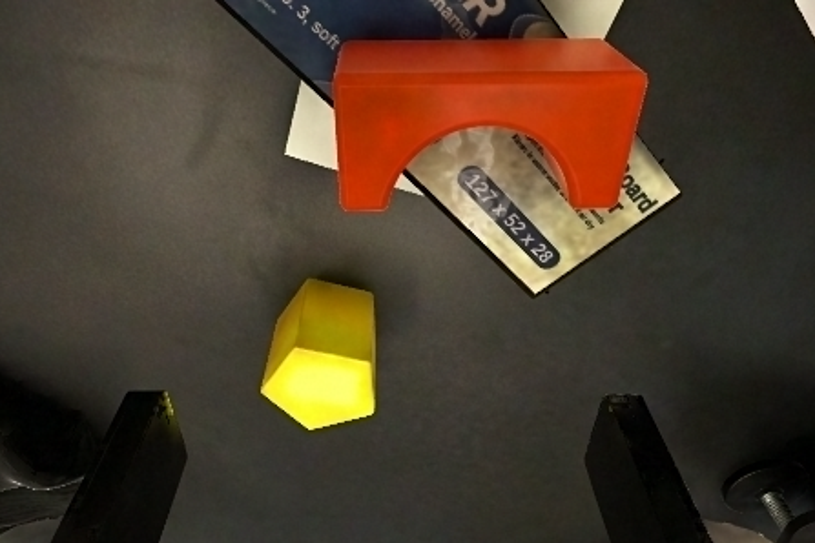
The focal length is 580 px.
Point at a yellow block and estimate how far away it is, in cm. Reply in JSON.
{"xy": [309, 356], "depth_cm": 19.1}
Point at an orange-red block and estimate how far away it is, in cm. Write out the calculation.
Position in the image: (392, 93)
Opposite edges: (335, 125), (637, 123)
Apparent span = √((637 - 335)² + (125 - 123)²) = 302 px
Physical span ≈ 6.0 cm
Distance = focal length × physical span / apparent span = 580 × 6.0 / 302 = 11.5 cm
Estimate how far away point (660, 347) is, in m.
0.245
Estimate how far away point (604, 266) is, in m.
0.220
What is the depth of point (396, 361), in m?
0.248
